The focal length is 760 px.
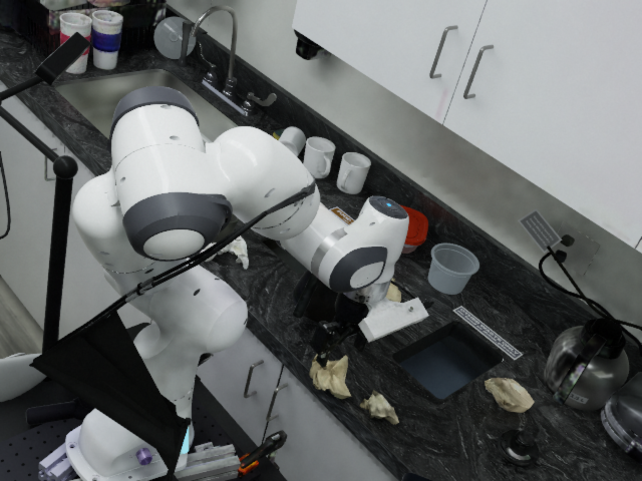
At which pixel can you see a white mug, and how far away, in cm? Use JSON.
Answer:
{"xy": [317, 159], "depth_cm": 204.9}

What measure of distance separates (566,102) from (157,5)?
1588mm

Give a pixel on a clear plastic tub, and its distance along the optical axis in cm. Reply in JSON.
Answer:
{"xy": [448, 267], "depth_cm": 186.5}

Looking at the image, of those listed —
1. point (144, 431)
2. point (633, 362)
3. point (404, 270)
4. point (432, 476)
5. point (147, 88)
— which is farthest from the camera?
point (404, 270)

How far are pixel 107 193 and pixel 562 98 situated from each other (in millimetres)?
772

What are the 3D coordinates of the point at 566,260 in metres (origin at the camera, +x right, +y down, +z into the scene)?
(0.558, 0.044, 1.725)

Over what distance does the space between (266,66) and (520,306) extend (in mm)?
1061

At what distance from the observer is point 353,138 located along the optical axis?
2119 millimetres

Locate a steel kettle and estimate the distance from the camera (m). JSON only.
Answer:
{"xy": [571, 383], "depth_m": 1.506}

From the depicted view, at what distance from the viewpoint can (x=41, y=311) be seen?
2.528m

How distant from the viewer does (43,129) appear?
2.135 metres

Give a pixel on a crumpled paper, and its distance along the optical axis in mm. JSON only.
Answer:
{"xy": [335, 376], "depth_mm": 1432}

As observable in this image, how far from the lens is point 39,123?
7.032ft

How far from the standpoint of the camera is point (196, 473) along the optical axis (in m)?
1.331

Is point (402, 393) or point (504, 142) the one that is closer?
point (504, 142)

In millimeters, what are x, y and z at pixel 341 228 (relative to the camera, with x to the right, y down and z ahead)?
(32, -18, 1192)

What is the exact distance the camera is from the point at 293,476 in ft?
5.480

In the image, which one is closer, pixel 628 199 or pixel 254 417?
pixel 628 199

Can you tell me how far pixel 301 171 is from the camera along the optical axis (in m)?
0.956

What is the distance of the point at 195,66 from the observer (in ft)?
8.190

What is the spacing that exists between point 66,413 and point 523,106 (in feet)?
3.277
